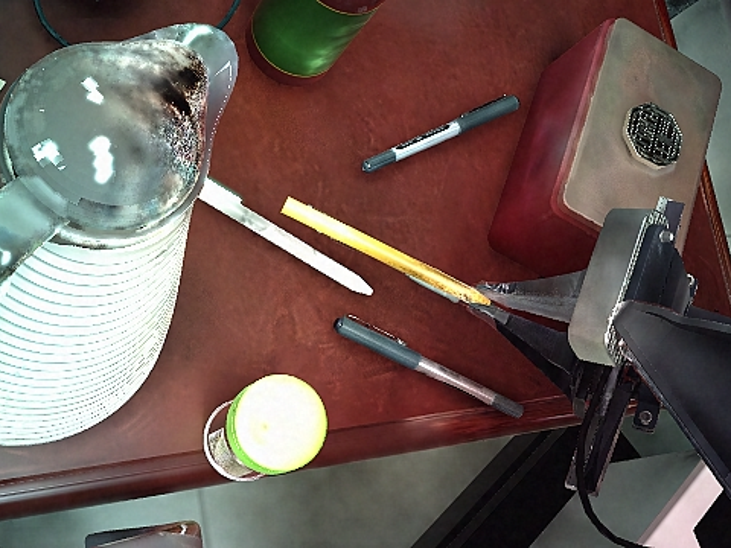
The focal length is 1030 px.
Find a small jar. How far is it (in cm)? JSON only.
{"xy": [258, 436], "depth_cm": 52.0}
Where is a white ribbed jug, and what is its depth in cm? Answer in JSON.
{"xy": [52, 282], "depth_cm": 38.3}
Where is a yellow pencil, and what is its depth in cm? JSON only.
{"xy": [448, 285], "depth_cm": 56.9}
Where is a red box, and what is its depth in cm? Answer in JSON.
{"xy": [527, 212], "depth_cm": 65.0}
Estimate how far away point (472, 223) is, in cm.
69.5
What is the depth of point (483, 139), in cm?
71.6
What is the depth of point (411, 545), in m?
1.305
